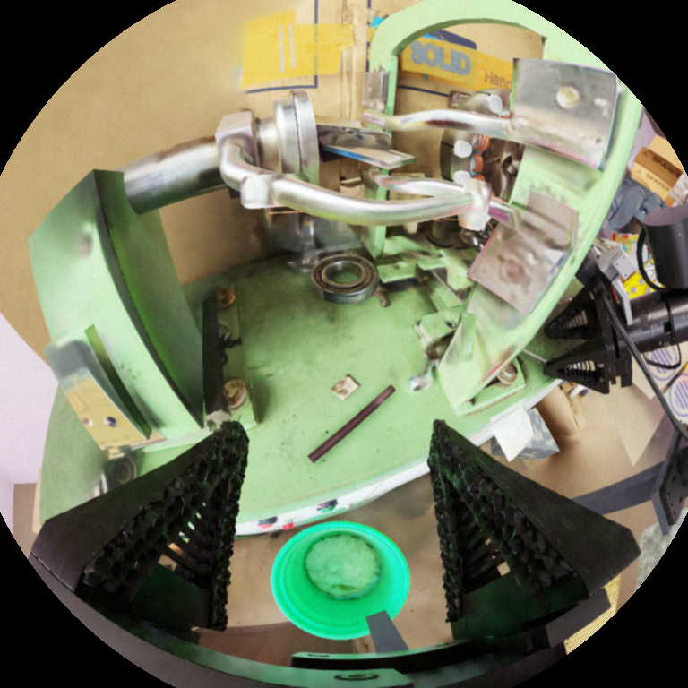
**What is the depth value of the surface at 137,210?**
11.8 centimeters.

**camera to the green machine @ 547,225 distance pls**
8.6 centimeters.

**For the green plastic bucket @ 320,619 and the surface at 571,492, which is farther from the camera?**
The surface at 571,492.

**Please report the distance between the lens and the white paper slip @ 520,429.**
22.3 centimeters.

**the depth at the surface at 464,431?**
20.6 centimeters.

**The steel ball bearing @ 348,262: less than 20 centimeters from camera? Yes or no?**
No.

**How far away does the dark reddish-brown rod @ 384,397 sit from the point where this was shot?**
21.9 centimeters.

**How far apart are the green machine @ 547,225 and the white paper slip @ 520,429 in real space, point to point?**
21.9 centimeters.

